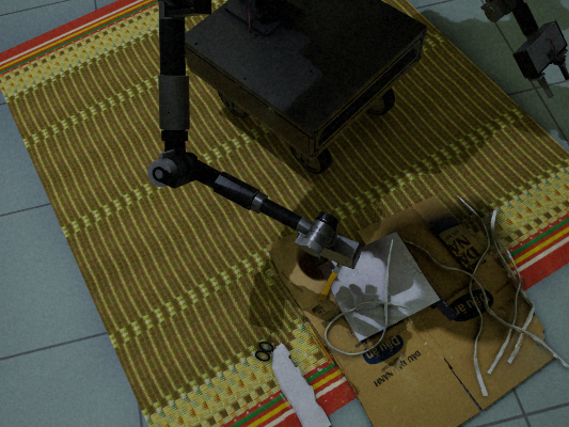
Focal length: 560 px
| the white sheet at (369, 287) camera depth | 5.4 ft. |
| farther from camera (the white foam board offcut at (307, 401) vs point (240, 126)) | Point (240, 126). |
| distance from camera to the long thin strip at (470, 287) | 5.3 ft. |
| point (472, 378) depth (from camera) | 5.0 ft. |
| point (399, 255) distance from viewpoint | 5.6 ft. |
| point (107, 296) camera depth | 5.6 ft. |
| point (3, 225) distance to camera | 6.0 ft. |
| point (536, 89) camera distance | 6.5 ft. |
